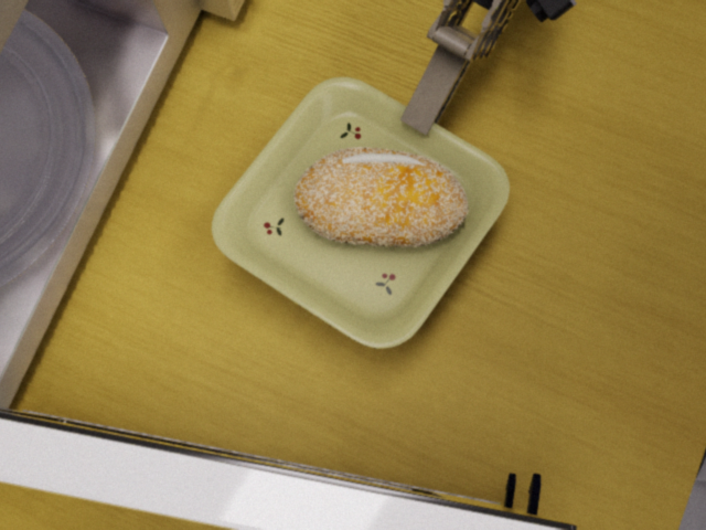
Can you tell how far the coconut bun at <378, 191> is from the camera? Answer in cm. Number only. 53.6
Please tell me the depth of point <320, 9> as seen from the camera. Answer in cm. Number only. 68.8
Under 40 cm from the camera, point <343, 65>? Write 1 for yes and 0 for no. 0
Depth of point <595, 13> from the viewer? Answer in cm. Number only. 68.1
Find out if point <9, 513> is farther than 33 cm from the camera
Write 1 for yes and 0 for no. 1
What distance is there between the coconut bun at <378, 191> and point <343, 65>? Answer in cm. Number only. 18.0
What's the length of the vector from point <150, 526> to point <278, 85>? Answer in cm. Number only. 34.0
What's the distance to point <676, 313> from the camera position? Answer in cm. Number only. 62.4
